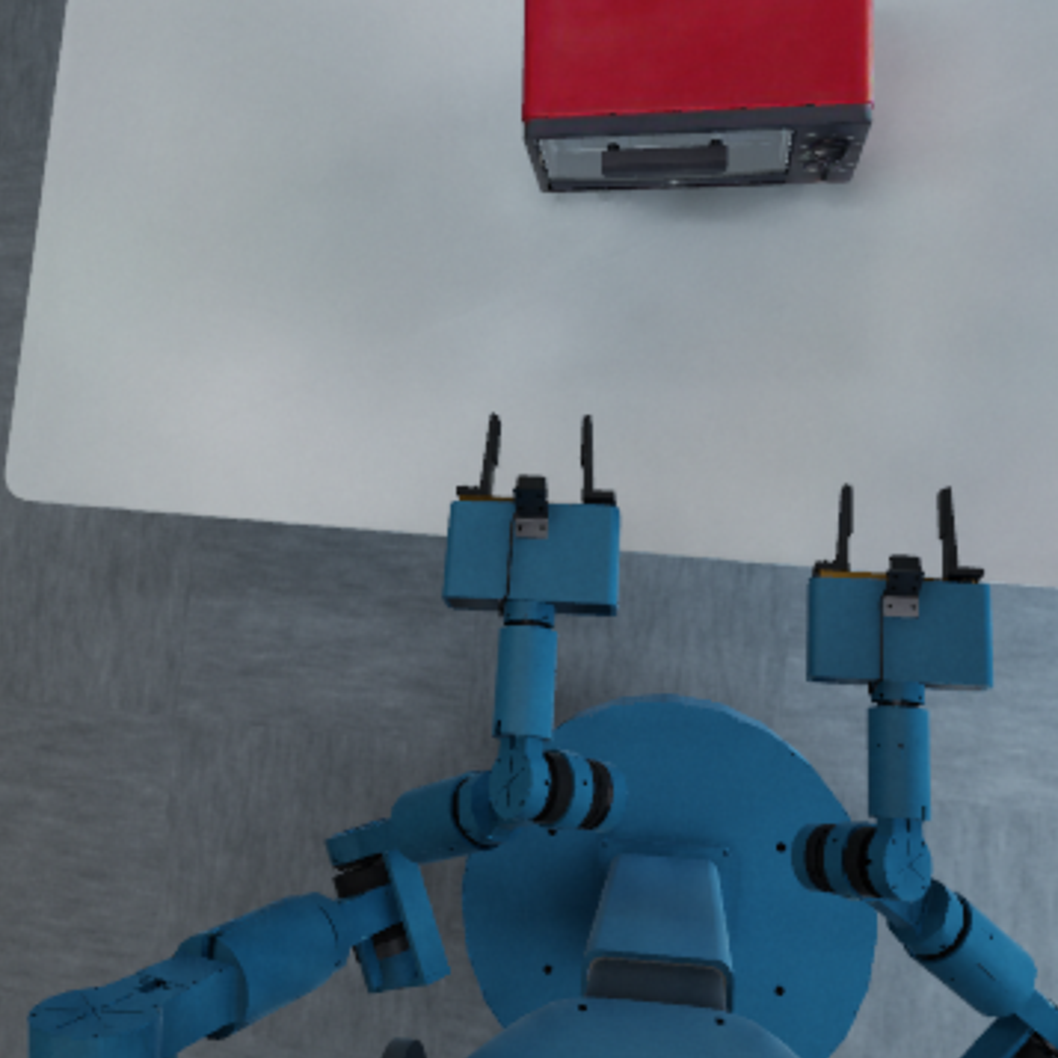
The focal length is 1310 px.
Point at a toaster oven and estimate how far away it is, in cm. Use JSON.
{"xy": [638, 102], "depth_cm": 126.6}
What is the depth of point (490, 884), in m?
1.83
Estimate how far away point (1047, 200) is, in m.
1.38
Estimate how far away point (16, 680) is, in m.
2.31
